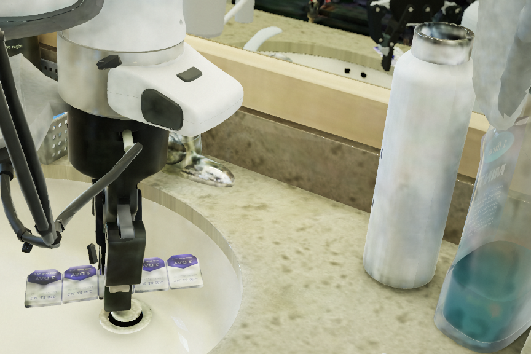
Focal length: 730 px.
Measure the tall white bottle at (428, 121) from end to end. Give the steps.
Actual size ≈ 25.0 cm
Edge pixels: (400, 288), (445, 22)
Size in pixels = √((445 - 400)² + (288 - 22)²) = 270 px
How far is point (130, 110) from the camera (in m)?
0.485
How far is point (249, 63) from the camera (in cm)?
83.9
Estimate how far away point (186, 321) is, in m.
0.856
